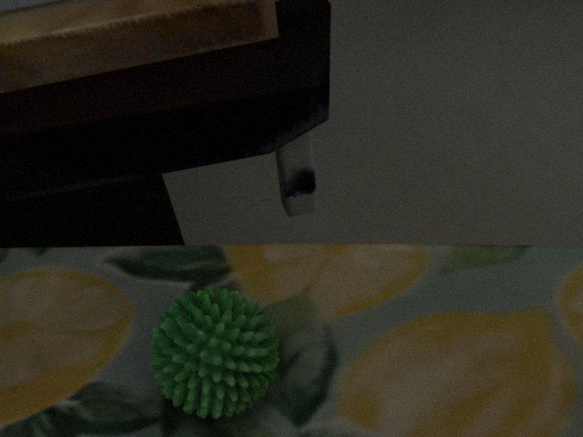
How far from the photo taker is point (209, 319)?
288 mm

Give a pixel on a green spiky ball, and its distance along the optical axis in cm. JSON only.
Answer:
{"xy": [209, 330], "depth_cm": 29.1}

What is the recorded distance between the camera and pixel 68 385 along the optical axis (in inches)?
12.83

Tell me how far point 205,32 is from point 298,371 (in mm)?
289

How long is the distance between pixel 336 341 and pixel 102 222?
88.6 centimetres

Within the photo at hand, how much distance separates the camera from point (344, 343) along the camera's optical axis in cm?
32.9

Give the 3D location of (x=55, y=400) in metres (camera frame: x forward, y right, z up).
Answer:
(0.321, -0.075, -0.058)

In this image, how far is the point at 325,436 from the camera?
297 millimetres

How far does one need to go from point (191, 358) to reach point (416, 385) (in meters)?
0.071

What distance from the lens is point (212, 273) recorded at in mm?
365

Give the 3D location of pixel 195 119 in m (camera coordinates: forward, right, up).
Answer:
(0.614, -0.058, 0.060)

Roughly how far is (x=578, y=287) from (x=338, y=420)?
0.323ft

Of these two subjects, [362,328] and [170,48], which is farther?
[170,48]

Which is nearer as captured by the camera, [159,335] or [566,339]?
[159,335]

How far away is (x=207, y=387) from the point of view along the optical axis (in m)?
0.287

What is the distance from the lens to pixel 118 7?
558 millimetres

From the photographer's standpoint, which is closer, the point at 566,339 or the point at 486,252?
the point at 566,339

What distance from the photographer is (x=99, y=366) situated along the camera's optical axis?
332 mm
